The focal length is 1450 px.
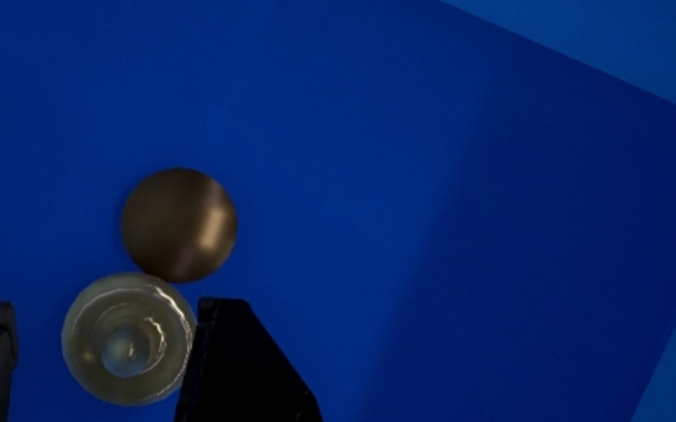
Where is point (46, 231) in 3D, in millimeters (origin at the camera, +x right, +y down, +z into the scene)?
(-25, 2, 125)

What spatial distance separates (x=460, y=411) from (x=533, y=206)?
1.9 centimetres

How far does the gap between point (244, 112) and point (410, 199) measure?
0.02 meters

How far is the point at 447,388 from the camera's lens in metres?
0.12

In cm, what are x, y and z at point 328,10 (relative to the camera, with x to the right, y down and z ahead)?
(-0.1, -1.7, 12.6)

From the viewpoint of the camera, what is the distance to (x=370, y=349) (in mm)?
125

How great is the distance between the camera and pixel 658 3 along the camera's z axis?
0.10 metres

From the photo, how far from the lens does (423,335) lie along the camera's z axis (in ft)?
0.41

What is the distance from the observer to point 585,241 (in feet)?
0.41

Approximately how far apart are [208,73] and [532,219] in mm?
31

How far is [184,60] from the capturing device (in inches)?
4.93

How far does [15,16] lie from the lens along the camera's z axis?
0.409 feet

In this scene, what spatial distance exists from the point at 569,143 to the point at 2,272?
5.0 centimetres

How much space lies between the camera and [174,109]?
125 mm

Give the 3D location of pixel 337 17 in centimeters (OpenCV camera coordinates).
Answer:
(0.0, -1.7, 12.6)

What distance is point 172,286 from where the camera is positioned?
122 mm

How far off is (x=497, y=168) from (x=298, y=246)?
0.061 ft
